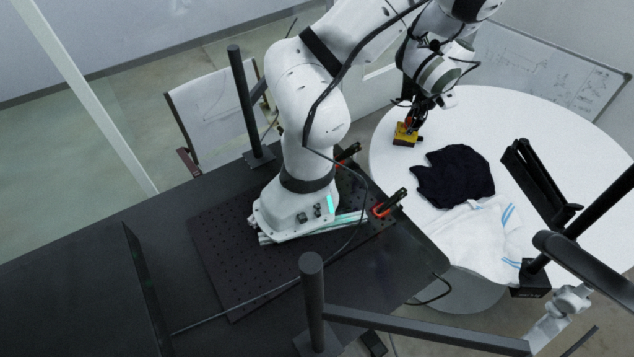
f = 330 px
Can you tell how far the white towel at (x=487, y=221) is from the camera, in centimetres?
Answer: roughly 97.6cm
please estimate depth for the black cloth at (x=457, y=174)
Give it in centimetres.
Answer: roughly 108.9cm
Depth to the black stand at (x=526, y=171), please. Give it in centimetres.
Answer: roughly 83.6cm
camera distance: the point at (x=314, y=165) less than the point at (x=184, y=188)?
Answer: yes
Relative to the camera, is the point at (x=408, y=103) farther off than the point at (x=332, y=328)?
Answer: yes
